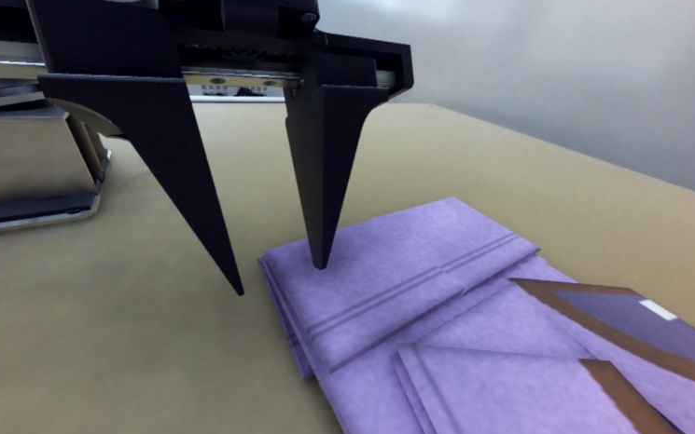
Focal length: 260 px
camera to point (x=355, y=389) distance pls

The photo places point (x=355, y=389) at a depth of 93 mm.

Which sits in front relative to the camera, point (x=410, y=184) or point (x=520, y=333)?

For point (x=410, y=184) versus point (x=520, y=333), closer to the camera is point (x=520, y=333).

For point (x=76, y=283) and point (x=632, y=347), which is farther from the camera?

Of point (x=76, y=283) and point (x=632, y=347), the one farther from the camera is point (x=76, y=283).

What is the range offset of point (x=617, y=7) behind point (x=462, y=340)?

From the viewpoint, point (x=617, y=7) is farther than point (x=462, y=340) by approximately 291 mm.

